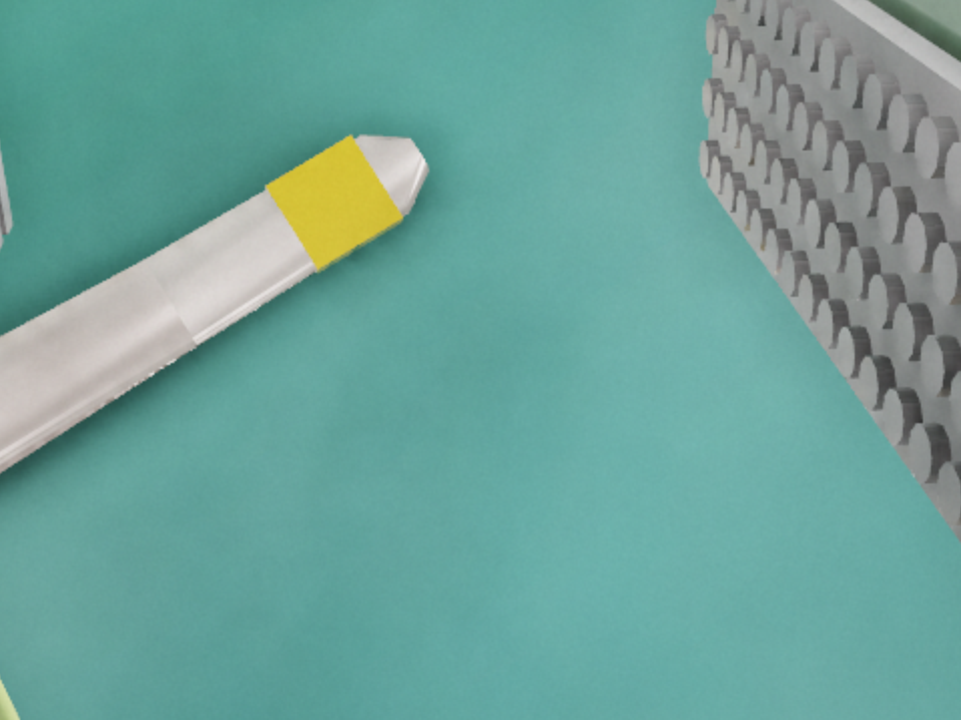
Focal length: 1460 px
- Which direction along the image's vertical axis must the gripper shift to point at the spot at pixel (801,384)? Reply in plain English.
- Nudge it down.
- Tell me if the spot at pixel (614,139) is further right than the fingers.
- Yes.
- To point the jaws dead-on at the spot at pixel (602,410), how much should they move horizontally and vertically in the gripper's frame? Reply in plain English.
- It needs 2.5 cm right and 3.8 cm down.
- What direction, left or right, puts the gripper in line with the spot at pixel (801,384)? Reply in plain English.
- From what I can see, right.
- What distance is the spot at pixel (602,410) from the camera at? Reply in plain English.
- About 14.8 cm.
